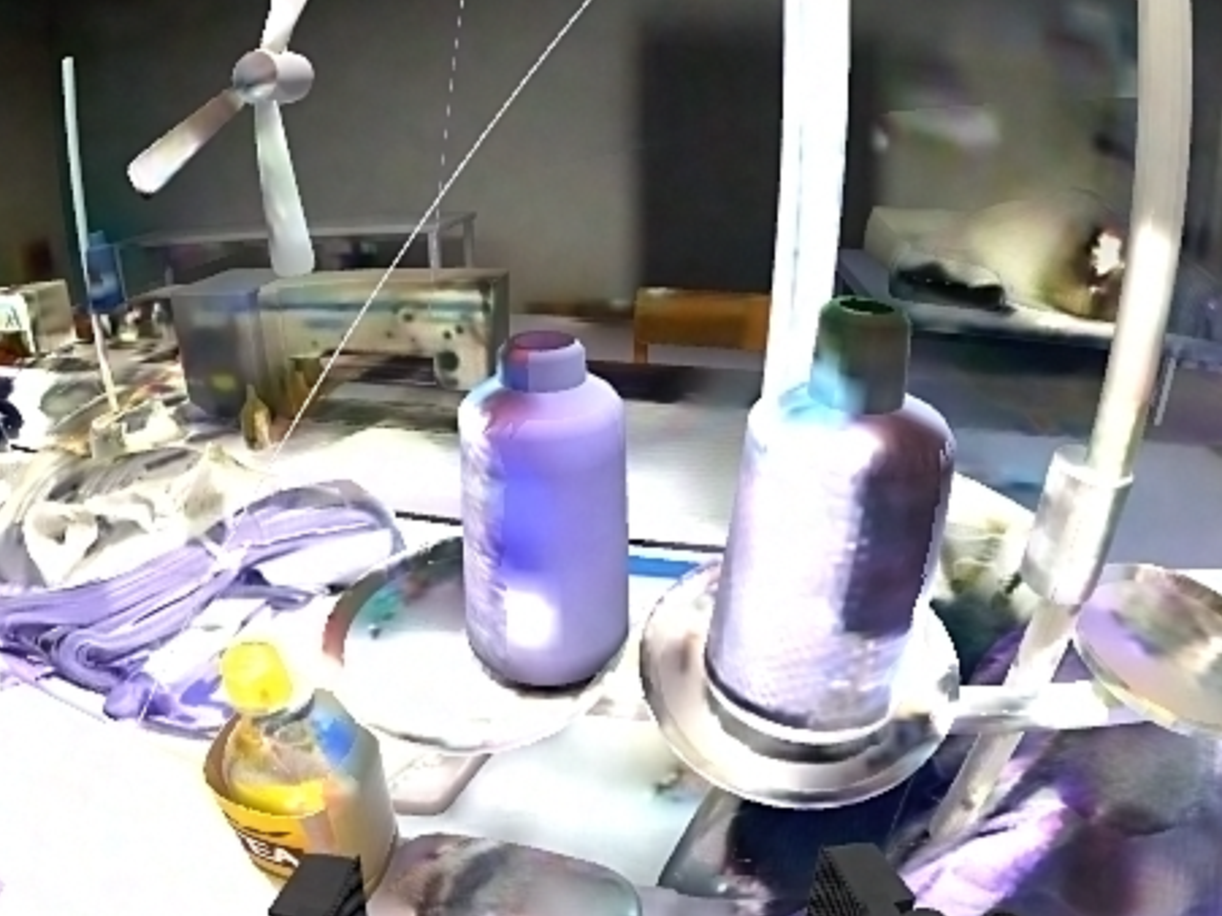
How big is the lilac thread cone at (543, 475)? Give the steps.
Physical size ≈ 12.1 cm
Opposite edges: (540, 330), (549, 685)
Apparent size = √((549 − 540)² + (685 − 330)²) = 355 px
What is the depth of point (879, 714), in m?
0.195
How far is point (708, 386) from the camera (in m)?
1.198
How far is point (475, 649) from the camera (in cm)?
24.3
